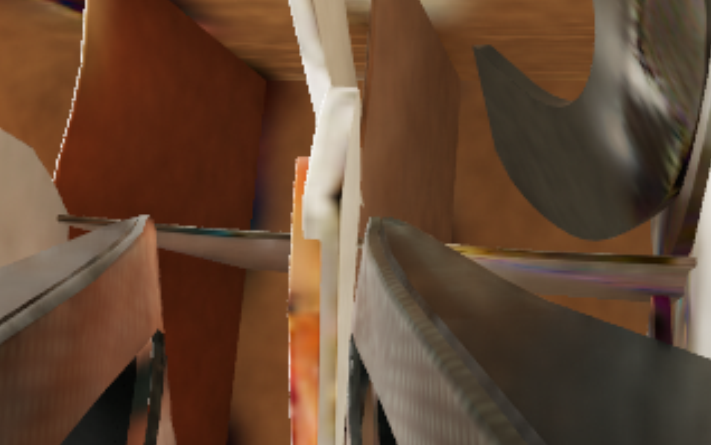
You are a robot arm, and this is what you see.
Question: the depth at pixel [202, 72]?
Answer: about 0.239 m

Question: Of pixel [416, 157] and pixel [374, 336], which lies nearer to the camera?
Answer: pixel [374, 336]

Question: What's the depth to pixel [273, 224]?
Answer: about 0.277 m

